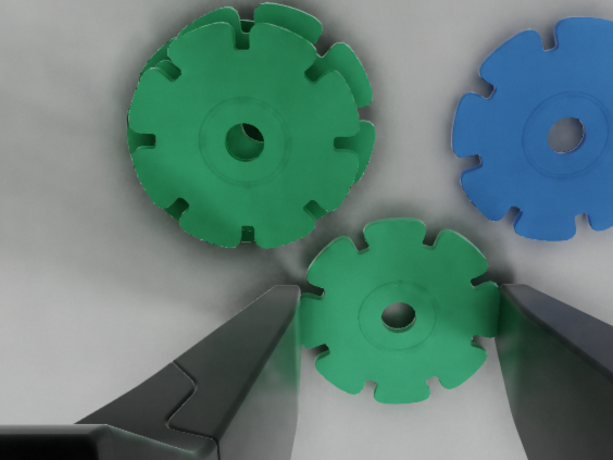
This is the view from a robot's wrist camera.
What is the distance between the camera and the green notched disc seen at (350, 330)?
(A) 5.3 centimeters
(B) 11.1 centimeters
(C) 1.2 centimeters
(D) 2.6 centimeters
B
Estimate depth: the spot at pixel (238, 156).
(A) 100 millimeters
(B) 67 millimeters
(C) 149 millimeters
A
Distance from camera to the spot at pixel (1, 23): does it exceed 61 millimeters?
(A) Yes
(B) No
A
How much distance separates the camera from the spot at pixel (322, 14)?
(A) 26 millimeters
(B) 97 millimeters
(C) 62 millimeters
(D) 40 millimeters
B
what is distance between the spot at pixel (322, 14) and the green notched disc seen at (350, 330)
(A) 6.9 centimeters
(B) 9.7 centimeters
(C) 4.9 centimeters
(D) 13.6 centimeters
C
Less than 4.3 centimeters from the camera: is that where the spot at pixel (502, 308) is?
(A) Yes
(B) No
B
